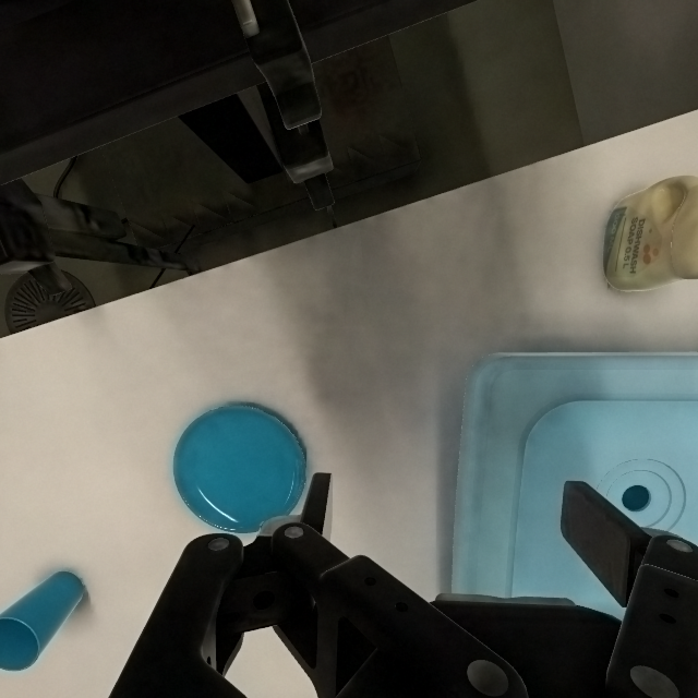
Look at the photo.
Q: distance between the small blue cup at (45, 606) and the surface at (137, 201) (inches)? About 25.4 inches apart.
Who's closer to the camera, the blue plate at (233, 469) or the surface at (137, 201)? The nearer one is the blue plate at (233, 469).
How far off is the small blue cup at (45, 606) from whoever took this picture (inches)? Estimated at 11.5 inches.
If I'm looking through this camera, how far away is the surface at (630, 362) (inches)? Around 7.7 inches.
